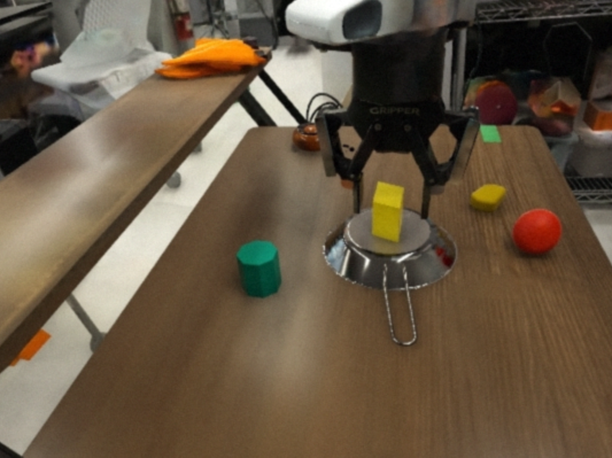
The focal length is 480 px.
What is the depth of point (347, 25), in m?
0.321
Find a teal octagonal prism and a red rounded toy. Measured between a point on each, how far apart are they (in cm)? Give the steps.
Teal octagonal prism: at (255, 256), depth: about 44.0 cm
Red rounded toy: at (532, 237), depth: about 45.2 cm
Gap in the image plane: about 26.3 cm
Depth gap = 45.2 - 44.0 = 1.2 cm
Distance = sqrt(gap in the image plane^2 + depth gap^2) = sqrt(26.3^2 + 1.2^2) = 26.3 cm
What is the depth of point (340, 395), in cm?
35.6
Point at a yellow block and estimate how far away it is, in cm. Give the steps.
Location: (389, 216)
Opposite edges: (386, 238), (389, 184)
Span in pixels = sqrt((389 - 386)^2 + (238 - 184)^2) = 54 px
Actual span: about 5.4 cm
Depth = focal length * actual span / span in pixels = 480 * 5.4 / 54 = 48.0 cm
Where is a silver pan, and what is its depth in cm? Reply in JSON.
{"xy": [407, 269], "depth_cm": 44.7}
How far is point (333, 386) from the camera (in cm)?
36.3
